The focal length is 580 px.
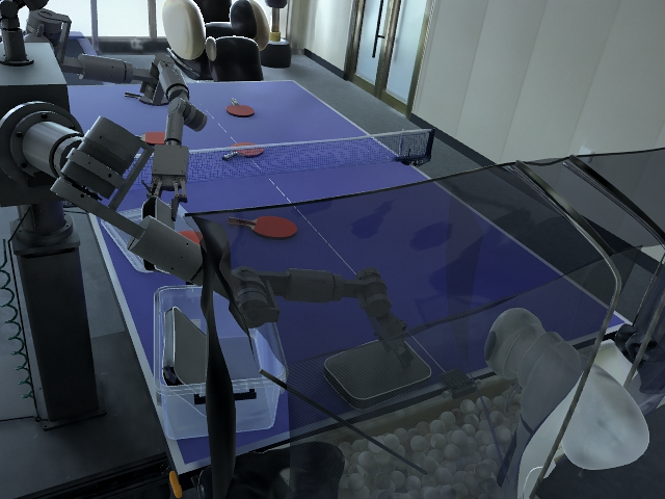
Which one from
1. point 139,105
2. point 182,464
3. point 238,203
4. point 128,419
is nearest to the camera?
point 182,464

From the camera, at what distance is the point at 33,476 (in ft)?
5.103

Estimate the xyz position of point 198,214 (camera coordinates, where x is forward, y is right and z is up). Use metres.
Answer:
(0.928, -0.213, 0.055)

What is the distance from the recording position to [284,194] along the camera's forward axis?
244.8 cm

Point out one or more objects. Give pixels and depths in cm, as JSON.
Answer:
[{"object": "ping pong net", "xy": [404, 159], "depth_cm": 292.0}, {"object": "black ball catch net", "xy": [430, 394], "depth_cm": 94.2}]

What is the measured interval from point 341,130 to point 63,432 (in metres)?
2.092

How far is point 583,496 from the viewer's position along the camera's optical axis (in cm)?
224.3

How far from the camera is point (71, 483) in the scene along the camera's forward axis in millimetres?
1564

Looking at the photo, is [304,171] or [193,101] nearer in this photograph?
[304,171]

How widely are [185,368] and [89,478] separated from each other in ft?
1.762

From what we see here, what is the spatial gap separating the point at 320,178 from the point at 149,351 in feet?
4.266

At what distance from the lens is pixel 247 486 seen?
4.071ft

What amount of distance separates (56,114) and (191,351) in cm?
62.1

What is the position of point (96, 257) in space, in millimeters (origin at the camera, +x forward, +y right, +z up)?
(3185, -1294, -42)

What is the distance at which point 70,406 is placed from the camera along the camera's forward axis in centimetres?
169.7

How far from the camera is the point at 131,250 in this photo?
40.74 inches

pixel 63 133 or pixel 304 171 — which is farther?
pixel 304 171

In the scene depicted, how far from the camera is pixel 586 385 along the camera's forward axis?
1.223 meters
